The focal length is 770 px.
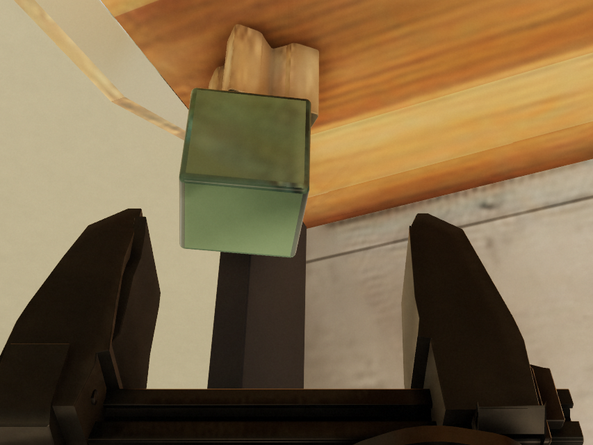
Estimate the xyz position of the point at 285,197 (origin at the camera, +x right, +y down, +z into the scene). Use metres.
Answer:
(-0.003, -0.006, 0.177)

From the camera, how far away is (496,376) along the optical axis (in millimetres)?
119

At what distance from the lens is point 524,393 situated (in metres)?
0.117

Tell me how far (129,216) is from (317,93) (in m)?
0.071

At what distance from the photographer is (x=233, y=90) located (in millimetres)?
191

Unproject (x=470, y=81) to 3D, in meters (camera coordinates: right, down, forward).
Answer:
(0.050, -0.041, 0.220)

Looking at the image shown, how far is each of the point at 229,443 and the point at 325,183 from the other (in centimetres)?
14.7

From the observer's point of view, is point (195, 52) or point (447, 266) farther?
point (195, 52)

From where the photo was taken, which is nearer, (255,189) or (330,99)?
(255,189)

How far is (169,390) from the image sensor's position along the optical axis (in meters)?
0.128

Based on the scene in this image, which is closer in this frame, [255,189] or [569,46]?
[255,189]

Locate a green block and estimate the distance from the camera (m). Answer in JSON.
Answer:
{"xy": [265, 197], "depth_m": 0.177}

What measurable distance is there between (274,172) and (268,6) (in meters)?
0.051

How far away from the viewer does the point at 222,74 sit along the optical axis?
0.215m

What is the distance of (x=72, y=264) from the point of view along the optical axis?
0.456 feet

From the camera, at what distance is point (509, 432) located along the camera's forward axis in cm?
11.2

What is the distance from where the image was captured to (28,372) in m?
0.119
